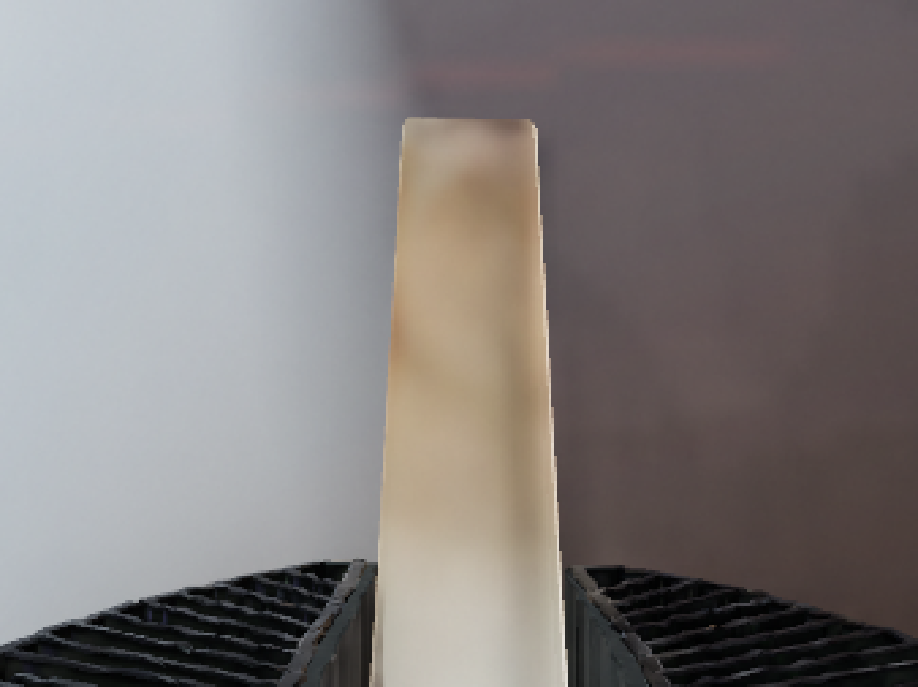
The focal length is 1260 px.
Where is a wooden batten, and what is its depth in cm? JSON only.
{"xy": [498, 571], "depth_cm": 11.9}
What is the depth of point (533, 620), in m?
0.116
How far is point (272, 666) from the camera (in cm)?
8.6
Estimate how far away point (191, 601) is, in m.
0.105
